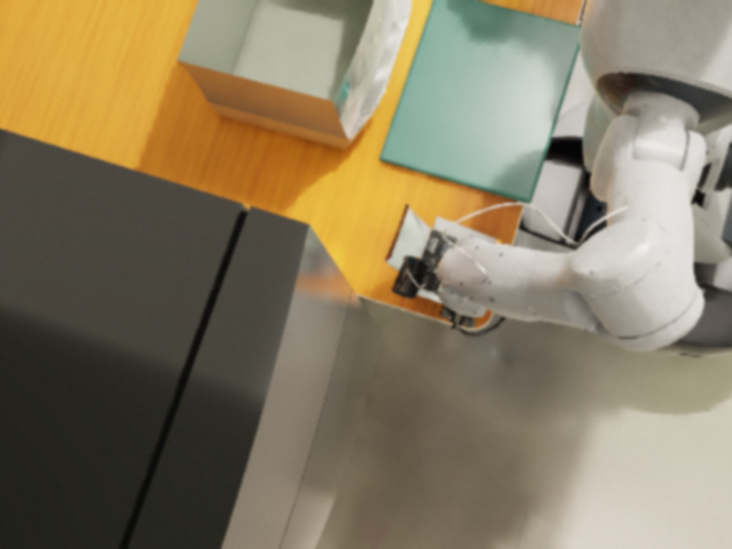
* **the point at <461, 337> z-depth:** 2.24 m.
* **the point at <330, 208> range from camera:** 1.54 m.
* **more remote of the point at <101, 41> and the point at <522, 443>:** The point at <522, 443>.
